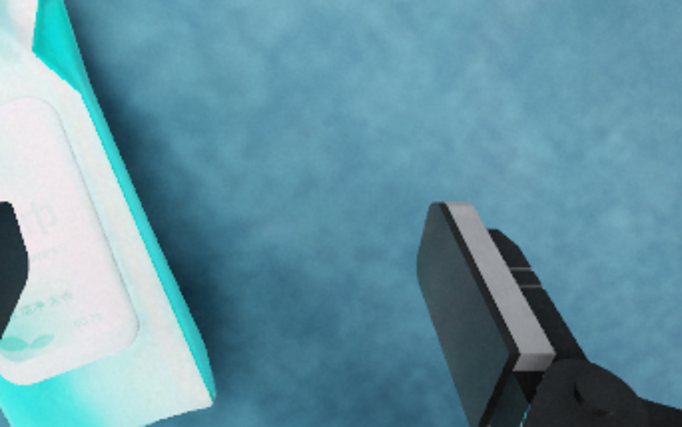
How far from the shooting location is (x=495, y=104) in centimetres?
24.5

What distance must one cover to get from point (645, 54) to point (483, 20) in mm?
73

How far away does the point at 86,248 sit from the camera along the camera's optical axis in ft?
0.597

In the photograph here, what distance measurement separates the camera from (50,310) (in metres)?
0.186

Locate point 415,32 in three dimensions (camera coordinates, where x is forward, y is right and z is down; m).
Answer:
(0.229, 0.030, -0.078)

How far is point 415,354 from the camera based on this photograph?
10.69 inches

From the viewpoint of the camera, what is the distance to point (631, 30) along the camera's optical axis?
9.73 inches

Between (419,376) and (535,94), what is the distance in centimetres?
14.0

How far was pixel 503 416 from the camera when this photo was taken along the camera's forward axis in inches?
3.57

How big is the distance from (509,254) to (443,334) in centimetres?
1.9

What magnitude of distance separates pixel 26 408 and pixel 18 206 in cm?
8.2

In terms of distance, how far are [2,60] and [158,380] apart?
0.132 metres

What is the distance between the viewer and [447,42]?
9.19 inches

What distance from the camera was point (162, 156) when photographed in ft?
0.731

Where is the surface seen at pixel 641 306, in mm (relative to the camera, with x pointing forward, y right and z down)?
(286, 136, 40)

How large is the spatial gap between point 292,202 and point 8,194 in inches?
4.58

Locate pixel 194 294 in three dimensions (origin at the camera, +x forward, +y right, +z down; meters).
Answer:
(0.243, -0.069, 0.037)

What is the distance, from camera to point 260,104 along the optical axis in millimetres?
225
